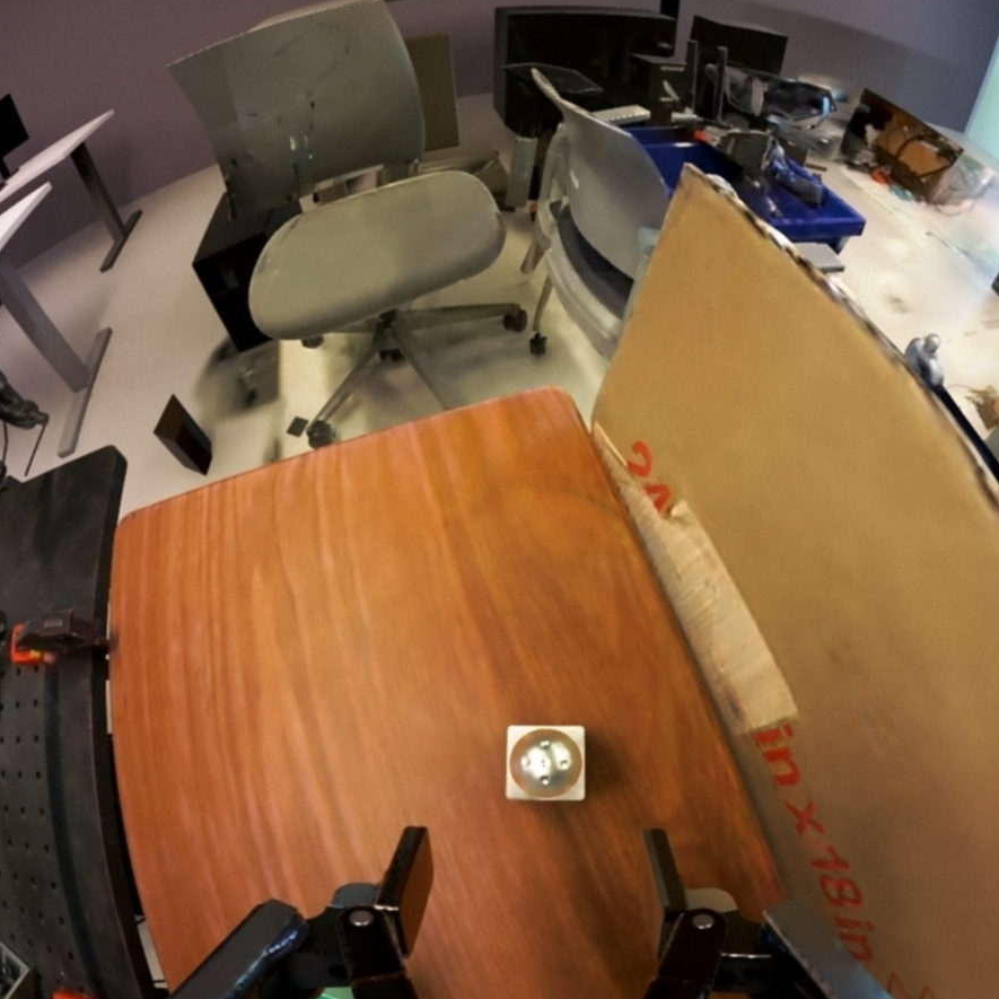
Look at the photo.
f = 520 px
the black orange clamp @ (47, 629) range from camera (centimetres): 20.5
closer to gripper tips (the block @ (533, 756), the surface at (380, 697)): block @ (533, 756)
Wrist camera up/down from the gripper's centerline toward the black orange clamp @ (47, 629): up
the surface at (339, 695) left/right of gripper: left
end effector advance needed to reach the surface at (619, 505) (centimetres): 16.5
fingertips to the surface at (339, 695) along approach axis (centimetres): 10.6
